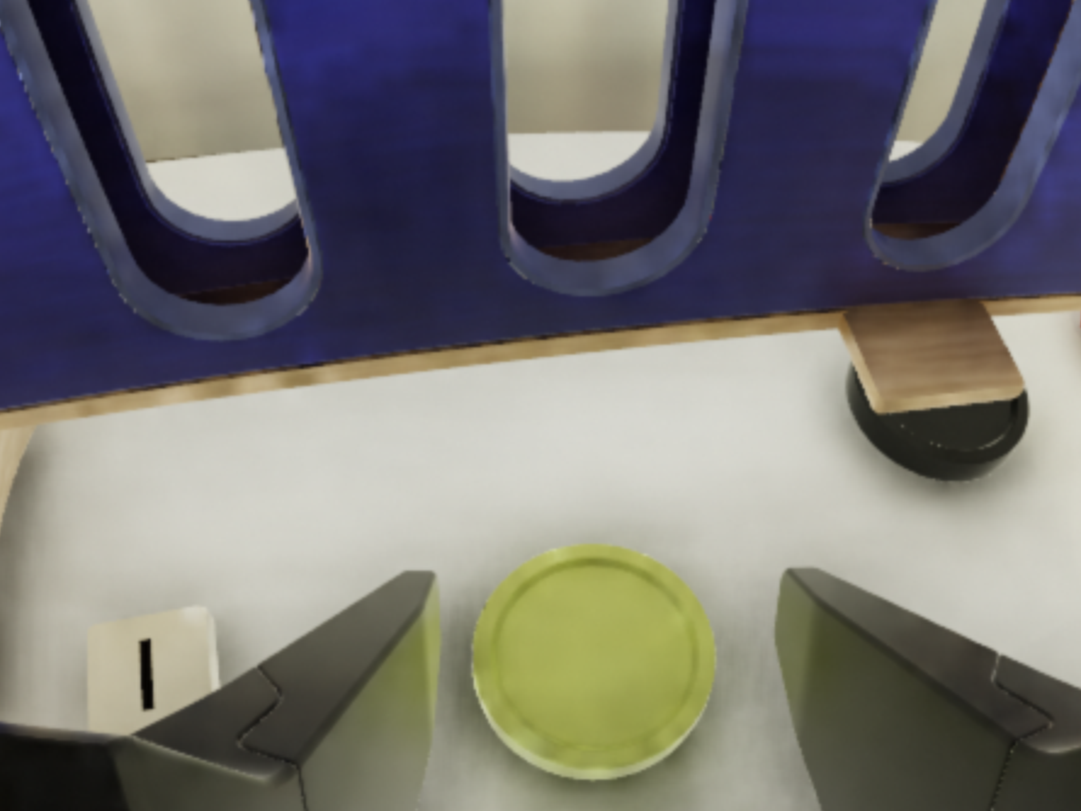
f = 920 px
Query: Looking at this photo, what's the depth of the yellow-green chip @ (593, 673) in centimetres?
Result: Approximately 11.8 centimeters
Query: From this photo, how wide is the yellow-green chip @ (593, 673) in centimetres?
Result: Approximately 3.2 centimeters
